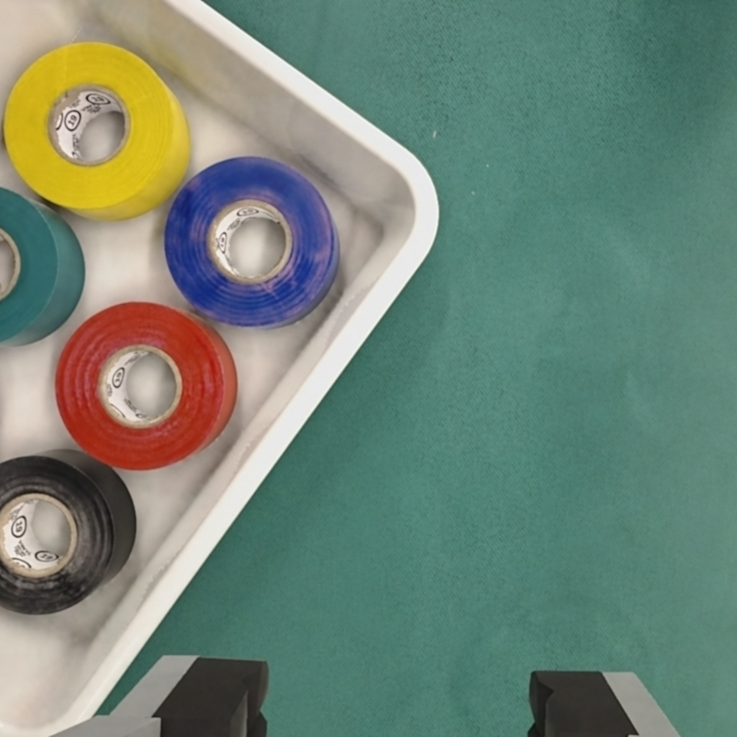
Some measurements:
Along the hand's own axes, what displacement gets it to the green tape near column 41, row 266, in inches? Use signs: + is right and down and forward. -6.4, -3.8, 6.5
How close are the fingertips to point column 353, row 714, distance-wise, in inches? 8.8
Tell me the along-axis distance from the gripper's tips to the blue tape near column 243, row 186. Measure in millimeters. 166
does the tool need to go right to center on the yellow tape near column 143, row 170 No.
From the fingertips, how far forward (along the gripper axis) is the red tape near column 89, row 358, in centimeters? 16.6
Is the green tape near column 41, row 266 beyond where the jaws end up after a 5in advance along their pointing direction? Yes.
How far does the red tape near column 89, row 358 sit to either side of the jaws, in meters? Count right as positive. -0.143
